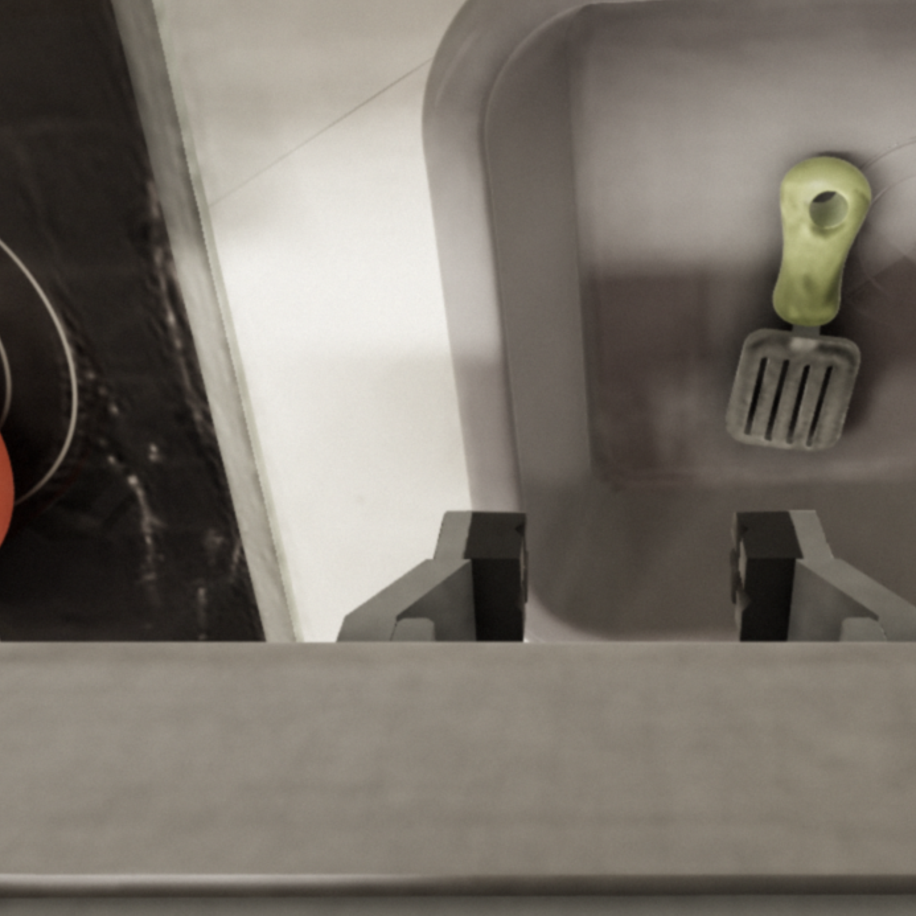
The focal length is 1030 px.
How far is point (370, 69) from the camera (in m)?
0.21
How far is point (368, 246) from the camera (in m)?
0.23
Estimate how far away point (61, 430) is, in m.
0.24
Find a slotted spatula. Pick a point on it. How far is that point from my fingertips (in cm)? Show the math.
Where the fingertips would meet: pixel (629, 538), depth ≈ 19.2 cm
Slotted spatula: pixel (820, 247), depth ≈ 27.0 cm
Forward = object depth − fingertip depth = 27.0 − 19.2 = 7.8 cm
Right of the fingertips ≈ 5.3 cm
Down from the fingertips ≈ -6.5 cm
Total distance = √(forward² + right² + down²) = √(7.8² + 5.3² + (-6.5)²) = 11.5 cm
